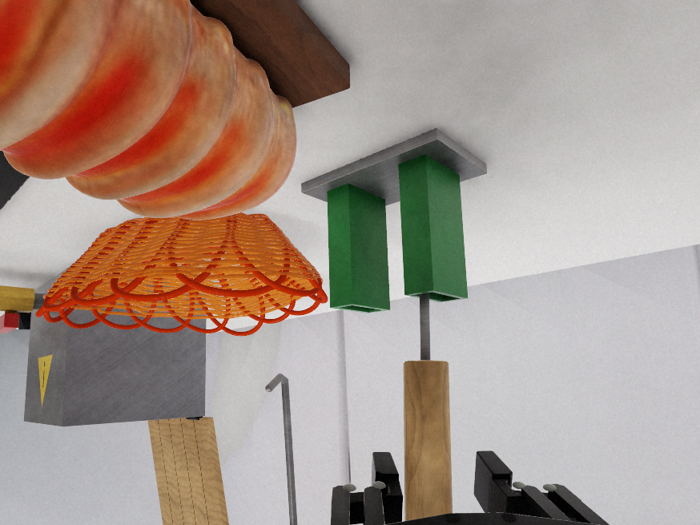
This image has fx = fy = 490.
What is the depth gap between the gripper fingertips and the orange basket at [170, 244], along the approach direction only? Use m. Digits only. 0.07
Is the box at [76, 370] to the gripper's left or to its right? left
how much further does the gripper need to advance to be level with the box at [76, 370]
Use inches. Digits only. 8
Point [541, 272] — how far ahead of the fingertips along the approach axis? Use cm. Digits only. 27
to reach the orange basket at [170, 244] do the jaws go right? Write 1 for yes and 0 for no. 0
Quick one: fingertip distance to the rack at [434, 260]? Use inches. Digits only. 3
